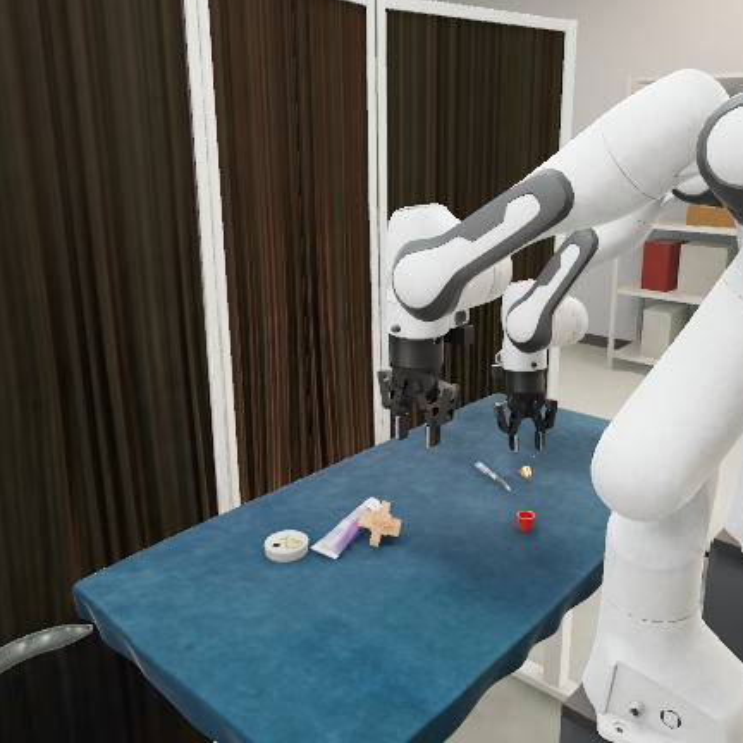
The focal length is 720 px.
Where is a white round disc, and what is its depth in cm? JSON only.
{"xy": [289, 547], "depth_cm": 119.1}
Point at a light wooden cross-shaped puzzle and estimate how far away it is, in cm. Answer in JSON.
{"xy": [391, 525], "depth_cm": 123.4}
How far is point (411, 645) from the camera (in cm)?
99.0
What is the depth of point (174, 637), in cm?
100.3
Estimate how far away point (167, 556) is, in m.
1.197
